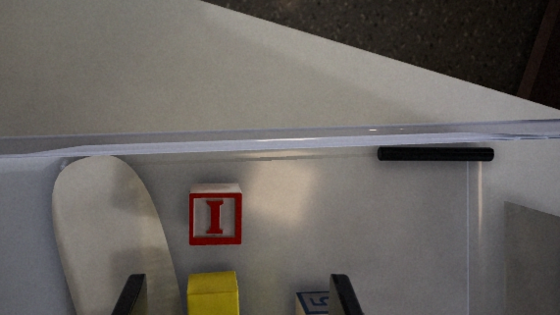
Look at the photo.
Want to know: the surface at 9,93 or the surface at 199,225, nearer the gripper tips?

surface at 199,225

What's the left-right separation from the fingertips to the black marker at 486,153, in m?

right by 0.158

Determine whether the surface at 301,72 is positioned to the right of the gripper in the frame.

yes

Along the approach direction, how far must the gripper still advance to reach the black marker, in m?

0.113

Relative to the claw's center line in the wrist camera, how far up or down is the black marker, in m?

up by 0.020

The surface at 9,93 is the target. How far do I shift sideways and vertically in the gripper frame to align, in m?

left by 0.141 and up by 0.060

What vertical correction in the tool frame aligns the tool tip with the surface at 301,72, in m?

up by 0.071

